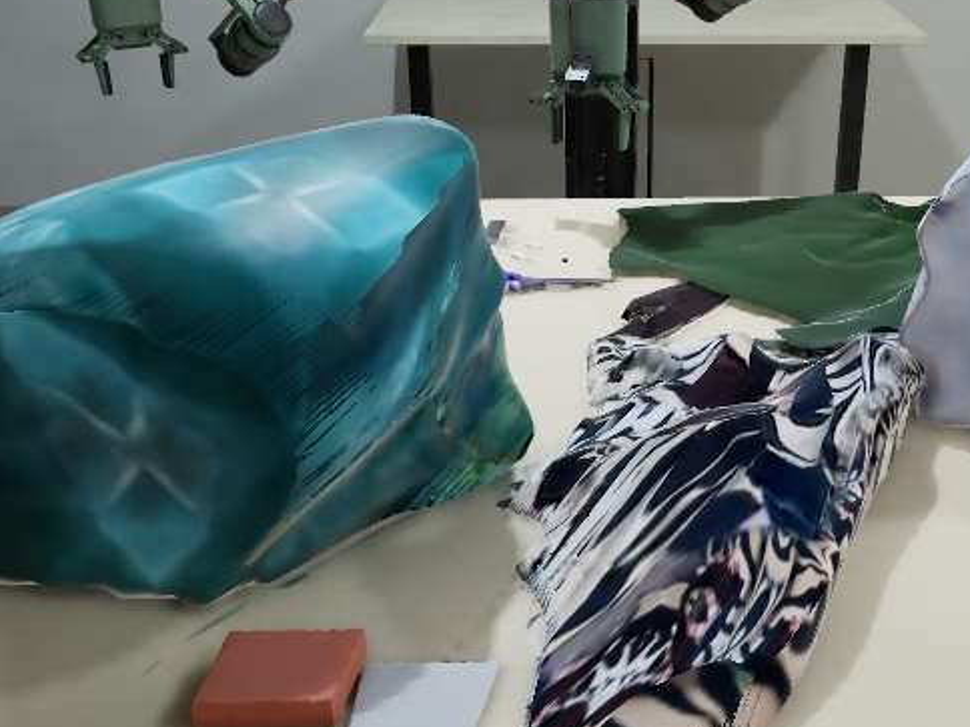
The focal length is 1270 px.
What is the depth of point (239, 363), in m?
0.846
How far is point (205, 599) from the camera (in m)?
0.924
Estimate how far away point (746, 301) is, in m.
1.433
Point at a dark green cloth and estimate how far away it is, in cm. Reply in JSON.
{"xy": [842, 255], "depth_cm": 156.6}
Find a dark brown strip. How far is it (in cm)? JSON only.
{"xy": [682, 297], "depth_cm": 144.9}
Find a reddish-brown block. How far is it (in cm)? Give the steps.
Pixel: (309, 679)
Endpoints: (202, 682), (356, 677)
Size in pixels = √((356 - 202)² + (682 - 677)²) = 154 px
Real size ≈ 9.7 cm
Distance from the camera = focal length × real size / size in pixels = 1270 × 9.7 / 154 = 80.0 cm
